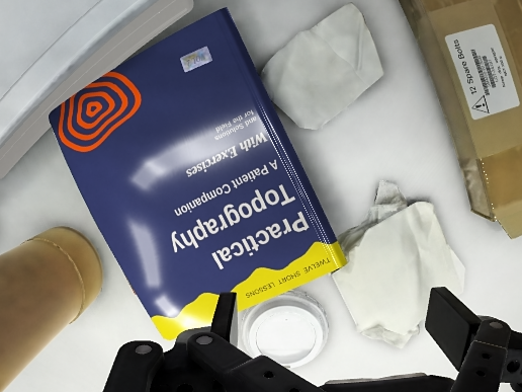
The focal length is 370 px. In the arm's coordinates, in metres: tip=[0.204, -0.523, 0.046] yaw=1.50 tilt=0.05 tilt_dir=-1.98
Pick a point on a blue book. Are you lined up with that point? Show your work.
Blue book: at (213, 218)
Going straight down, the gripper lands at: (308, 226)
Gap right in the picture: about -0.079 m
Gap up in the picture: about 0.006 m
Picture right, in the arm's axes = (cos(yaw), sin(yaw)) = (cos(1.50), sin(1.50)) = (0.071, 0.997)
Picture up, in the arm's axes = (-sin(yaw), cos(yaw)) = (-0.997, 0.071)
Move = gap right * picture right + gap up * picture up = -0.079 * (0.071, 0.997) + 0.006 * (-0.997, 0.071) = (-0.012, -0.078) m
Target = tip + move = (0.204, -0.523) + (-0.012, -0.078) = (0.192, -0.601) m
Distance to move = sqrt((-0.012)^2 + (-0.078)^2) = 0.079 m
Lined up (within 0.02 m)? 0.079 >= 0.02, so no
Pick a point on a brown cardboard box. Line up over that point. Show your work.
Brown cardboard box: at (495, 22)
Going straight down, the gripper lands at: (308, 226)
Gap right in the picture: about 0.160 m
Gap up in the picture: about 0.185 m
Picture right, in the arm's axes = (cos(yaw), sin(yaw)) = (cos(1.50), sin(1.50)) = (0.071, 0.997)
Picture up, in the arm's axes = (-sin(yaw), cos(yaw)) = (-0.997, 0.071)
Move = gap right * picture right + gap up * picture up = 0.160 * (0.071, 0.997) + 0.185 * (-0.997, 0.071) = (-0.173, 0.173) m
Target = tip + move = (0.204, -0.523) + (-0.173, 0.173) = (0.031, -0.350) m
Distance to move = sqrt((-0.173)^2 + 0.173^2) = 0.245 m
Already lined up (within 0.02 m)? 0.245 >= 0.02, so no
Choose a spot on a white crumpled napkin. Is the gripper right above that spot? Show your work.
White crumpled napkin: at (397, 249)
Going straight down, the gripper lands at: (308, 226)
Gap right in the picture: about 0.088 m
Gap up in the picture: about -0.030 m
Picture right, in the arm's axes = (cos(yaw), sin(yaw)) = (cos(1.50), sin(1.50)) = (0.071, 0.997)
Picture up, in the arm's axes = (-sin(yaw), cos(yaw)) = (-0.997, 0.071)
Move = gap right * picture right + gap up * picture up = 0.088 * (0.071, 0.997) + (-0.030) * (-0.997, 0.071) = (0.036, 0.086) m
Target = tip + move = (0.204, -0.523) + (0.036, 0.086) = (0.240, -0.437) m
Distance to move = sqrt(0.036^2 + 0.086^2) = 0.093 m
Lined up (within 0.02 m)? 0.093 >= 0.02, so no
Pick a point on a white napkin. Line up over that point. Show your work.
White napkin: at (331, 61)
Going straight down, the gripper lands at: (308, 226)
Gap right in the picture: about 0.022 m
Gap up in the picture: about 0.144 m
Picture right, in the arm's axes = (cos(yaw), sin(yaw)) = (cos(1.50), sin(1.50)) = (0.071, 0.997)
Picture up, in the arm's axes = (-sin(yaw), cos(yaw)) = (-0.997, 0.071)
Move = gap right * picture right + gap up * picture up = 0.022 * (0.071, 0.997) + 0.144 * (-0.997, 0.071) = (-0.142, 0.032) m
Target = tip + move = (0.204, -0.523) + (-0.142, 0.032) = (0.062, -0.491) m
Distance to move = sqrt((-0.142)^2 + 0.032^2) = 0.146 m
Already lined up (within 0.02 m)? 0.146 >= 0.02, so no
